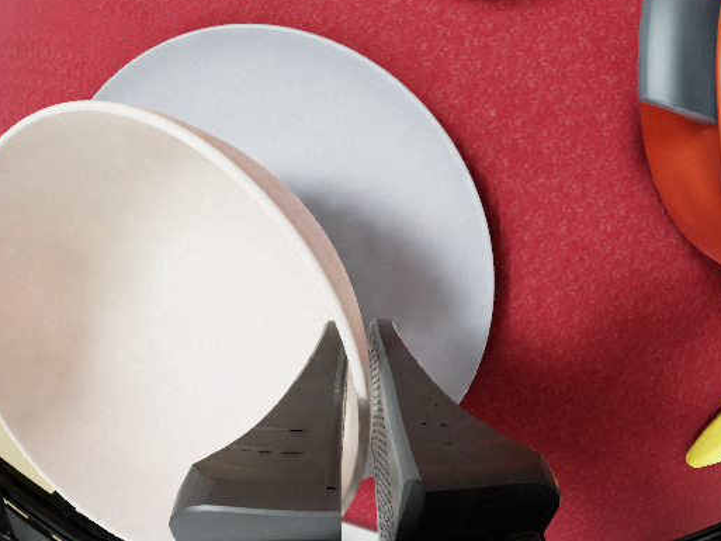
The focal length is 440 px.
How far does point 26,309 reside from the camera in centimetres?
13.8

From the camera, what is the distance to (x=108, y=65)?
0.186m

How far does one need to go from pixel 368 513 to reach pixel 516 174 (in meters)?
0.202

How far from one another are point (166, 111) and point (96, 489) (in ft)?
0.524

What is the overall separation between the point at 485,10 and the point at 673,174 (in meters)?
0.098

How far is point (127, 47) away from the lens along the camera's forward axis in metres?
0.182

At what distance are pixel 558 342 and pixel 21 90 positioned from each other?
0.329m

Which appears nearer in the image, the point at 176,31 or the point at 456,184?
the point at 456,184

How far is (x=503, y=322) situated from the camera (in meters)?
0.190

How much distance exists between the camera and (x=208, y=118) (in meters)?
0.173

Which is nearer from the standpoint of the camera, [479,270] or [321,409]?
[321,409]

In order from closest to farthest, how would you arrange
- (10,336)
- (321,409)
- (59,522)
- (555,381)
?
(321,409) < (10,336) < (555,381) < (59,522)

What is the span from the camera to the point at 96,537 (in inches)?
13.26

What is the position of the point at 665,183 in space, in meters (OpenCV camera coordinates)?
(0.121, -0.035, 0.145)

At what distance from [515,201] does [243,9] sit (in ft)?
0.479

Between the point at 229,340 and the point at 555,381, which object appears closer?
the point at 229,340

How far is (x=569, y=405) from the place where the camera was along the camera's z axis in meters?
0.195

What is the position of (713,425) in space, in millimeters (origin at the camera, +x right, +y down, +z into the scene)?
(186, 79, 170)

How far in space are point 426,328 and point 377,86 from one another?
0.317 ft

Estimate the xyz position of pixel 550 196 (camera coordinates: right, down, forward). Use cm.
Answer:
(7.9, -3.1, 17.2)

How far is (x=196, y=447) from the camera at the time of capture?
0.164 m

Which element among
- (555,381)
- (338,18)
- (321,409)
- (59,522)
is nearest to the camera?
(321,409)

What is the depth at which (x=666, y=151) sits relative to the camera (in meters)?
0.133
